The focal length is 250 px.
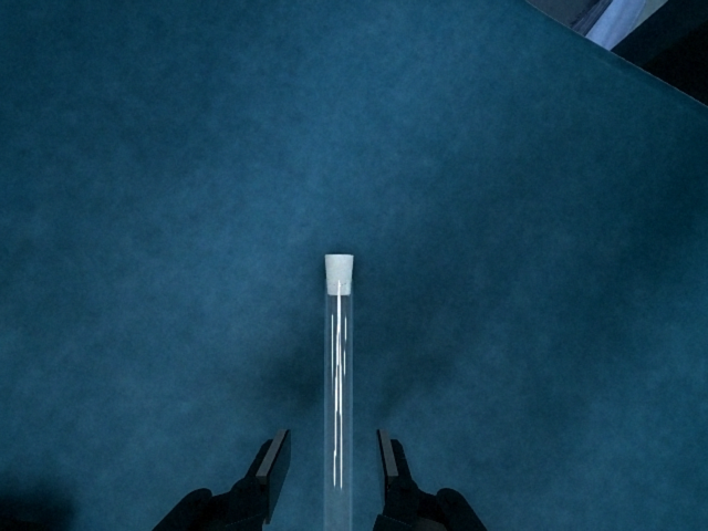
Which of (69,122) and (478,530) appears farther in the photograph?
(69,122)

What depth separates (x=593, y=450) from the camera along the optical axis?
18.2 cm

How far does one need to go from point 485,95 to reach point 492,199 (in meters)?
0.08

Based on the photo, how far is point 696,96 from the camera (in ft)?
0.92

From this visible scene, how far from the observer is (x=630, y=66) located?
0.19 m

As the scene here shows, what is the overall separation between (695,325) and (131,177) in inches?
17.10

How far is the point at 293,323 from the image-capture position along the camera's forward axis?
0.598 ft

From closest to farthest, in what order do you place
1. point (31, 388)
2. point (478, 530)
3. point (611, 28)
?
point (478, 530), point (31, 388), point (611, 28)

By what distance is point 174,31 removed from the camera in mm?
187

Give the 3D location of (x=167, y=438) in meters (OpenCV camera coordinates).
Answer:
(-0.135, 0.126, 0.180)

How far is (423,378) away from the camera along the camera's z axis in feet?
0.60

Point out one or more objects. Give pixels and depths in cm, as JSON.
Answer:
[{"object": "glass test tube", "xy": [334, 366], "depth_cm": 16.2}, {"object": "white stopper", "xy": [334, 267], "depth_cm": 16.4}]

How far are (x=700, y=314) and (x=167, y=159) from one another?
414 millimetres

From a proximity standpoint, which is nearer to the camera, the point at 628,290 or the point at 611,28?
the point at 628,290

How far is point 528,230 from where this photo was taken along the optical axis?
0.608 ft

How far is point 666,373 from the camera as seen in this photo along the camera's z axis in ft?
0.60

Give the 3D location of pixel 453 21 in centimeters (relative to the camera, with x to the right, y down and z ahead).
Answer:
(7.5, -18.6, 18.8)

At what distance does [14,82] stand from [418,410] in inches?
15.23
